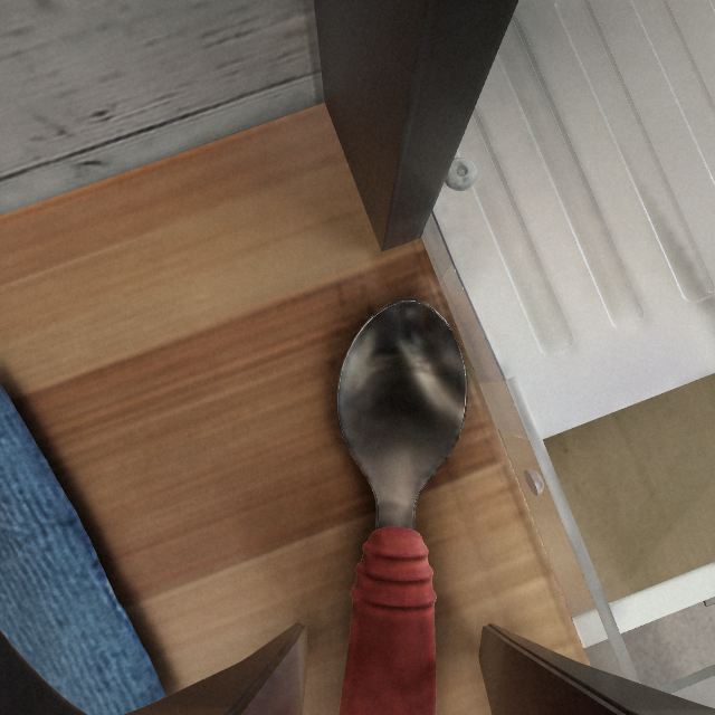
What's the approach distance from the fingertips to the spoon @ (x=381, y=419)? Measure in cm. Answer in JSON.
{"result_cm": 2.6}
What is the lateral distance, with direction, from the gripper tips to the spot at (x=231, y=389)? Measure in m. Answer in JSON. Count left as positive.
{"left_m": 0.041}
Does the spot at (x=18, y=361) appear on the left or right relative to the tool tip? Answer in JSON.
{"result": "left"}
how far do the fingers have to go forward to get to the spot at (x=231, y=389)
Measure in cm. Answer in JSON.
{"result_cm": 3.2}
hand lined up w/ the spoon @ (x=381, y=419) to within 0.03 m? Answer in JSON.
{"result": false}
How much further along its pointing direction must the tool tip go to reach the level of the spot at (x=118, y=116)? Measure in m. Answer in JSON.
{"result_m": 0.041}
